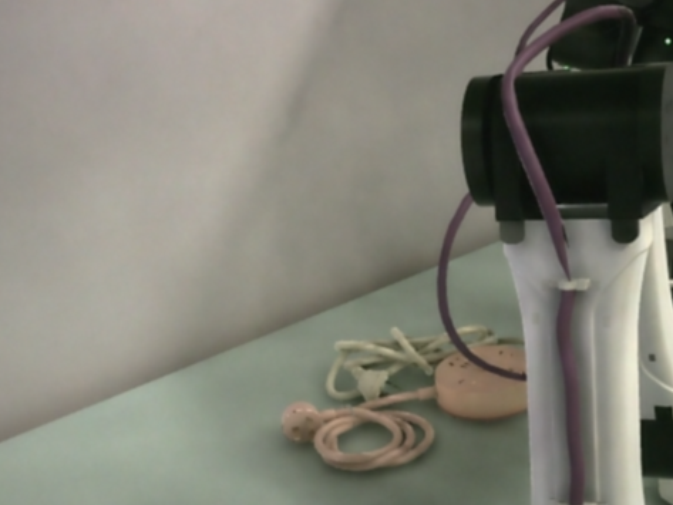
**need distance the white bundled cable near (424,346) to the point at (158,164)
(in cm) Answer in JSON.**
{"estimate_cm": 34.7}

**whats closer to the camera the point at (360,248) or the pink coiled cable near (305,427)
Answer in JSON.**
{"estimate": "pink coiled cable near (305,427)"}

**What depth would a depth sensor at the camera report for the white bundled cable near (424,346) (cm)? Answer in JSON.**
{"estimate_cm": 118.1}

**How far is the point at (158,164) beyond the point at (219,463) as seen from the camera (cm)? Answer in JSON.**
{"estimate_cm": 17.4}

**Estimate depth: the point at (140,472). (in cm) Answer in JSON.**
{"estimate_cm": 106.1}

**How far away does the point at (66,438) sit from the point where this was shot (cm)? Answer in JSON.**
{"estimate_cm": 115.2}

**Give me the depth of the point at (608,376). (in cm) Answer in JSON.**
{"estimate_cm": 50.8}

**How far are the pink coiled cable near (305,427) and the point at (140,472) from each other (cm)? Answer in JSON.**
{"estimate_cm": 15.9}

